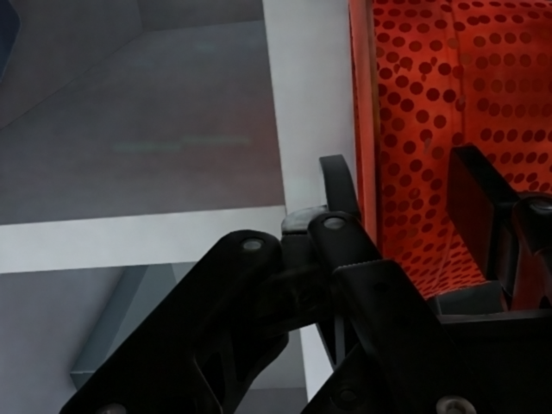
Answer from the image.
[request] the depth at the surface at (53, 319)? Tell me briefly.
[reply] Looking through the camera, the surface at (53, 319) is about 380 mm away.
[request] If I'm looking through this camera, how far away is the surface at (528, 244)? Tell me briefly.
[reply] The camera is separated from the surface at (528, 244) by 110 mm.
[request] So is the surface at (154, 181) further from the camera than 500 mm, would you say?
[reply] no
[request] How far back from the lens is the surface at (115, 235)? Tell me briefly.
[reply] From where the picture was taken, the surface at (115, 235) is about 216 mm away.
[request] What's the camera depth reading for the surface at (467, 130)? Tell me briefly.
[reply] The camera sees the surface at (467, 130) at a depth of 199 mm.
